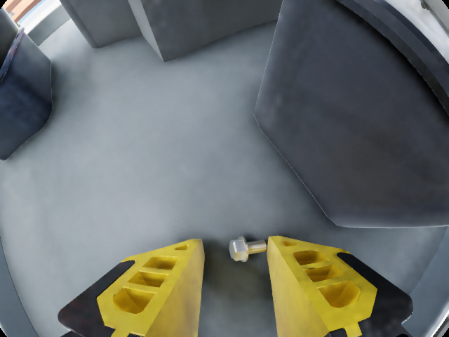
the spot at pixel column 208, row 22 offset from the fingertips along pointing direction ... 7.4 cm
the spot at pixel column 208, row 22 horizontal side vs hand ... left
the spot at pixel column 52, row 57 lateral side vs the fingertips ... left
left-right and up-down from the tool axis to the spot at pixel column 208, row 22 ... 1.9 cm left, then 12.5 cm up
